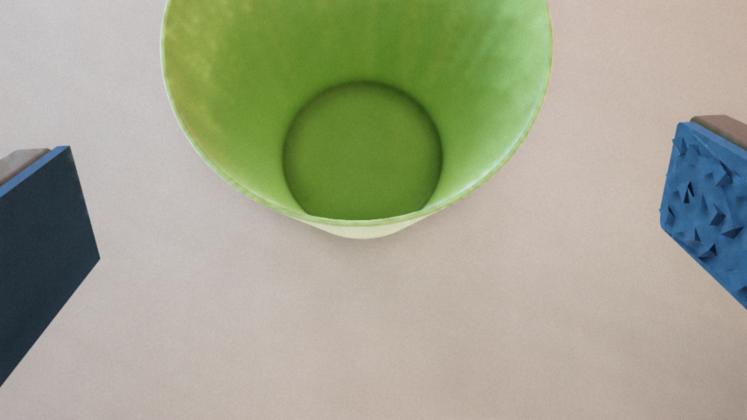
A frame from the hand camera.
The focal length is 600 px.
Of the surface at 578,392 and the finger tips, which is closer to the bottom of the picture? the surface at 578,392
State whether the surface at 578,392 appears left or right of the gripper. right
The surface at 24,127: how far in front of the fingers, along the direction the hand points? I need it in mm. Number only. 105
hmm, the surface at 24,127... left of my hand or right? left
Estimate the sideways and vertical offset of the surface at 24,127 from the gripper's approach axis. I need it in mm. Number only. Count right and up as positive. (-113, -21)
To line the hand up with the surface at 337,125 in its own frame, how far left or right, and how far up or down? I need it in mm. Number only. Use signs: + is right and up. (-9, -19)
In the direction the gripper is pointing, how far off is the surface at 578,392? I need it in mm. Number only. 50
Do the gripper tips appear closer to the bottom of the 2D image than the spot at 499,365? no
